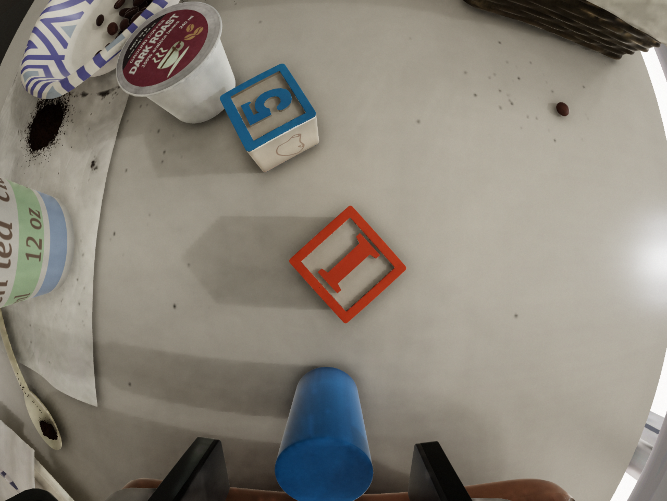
The distance separating the spoon at pixel 40,422 from the fingertips is 229mm.
Measured in the wrist cam image, the coffee pod at pixel 167,52's vertical distance from the end effector's aim line is 142mm up.
In gripper coordinates, the vertical delta from the gripper's pointing axis to the small block at pixel 270,104 is 121mm up.
The distance between the lens and the small block at pixel 270,104 is 107mm.
The approach depth from the fingertips to the coffee pod at pixel 167,52 is about 10mm.
